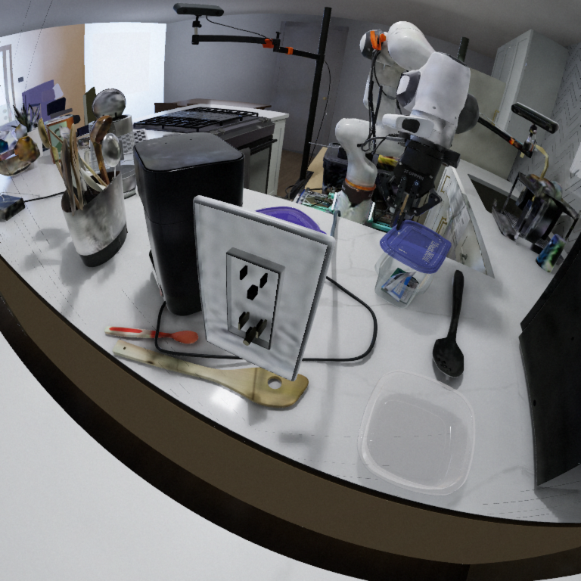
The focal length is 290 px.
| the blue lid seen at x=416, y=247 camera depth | 509 mm |
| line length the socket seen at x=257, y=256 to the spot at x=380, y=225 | 1068 mm |
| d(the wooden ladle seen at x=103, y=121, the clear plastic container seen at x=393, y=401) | 798 mm |
